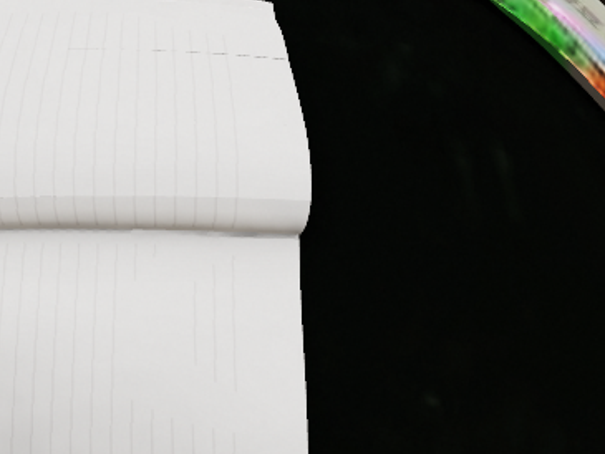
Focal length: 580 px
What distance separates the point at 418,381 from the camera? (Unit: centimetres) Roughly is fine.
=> 24 centimetres
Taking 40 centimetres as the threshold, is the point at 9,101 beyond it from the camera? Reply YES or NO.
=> NO
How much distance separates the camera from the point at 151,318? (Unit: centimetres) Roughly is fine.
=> 22 centimetres
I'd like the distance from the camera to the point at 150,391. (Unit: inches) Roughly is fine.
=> 8 inches
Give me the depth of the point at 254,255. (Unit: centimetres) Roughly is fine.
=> 24 centimetres
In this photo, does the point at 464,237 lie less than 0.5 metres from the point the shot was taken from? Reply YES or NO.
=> YES
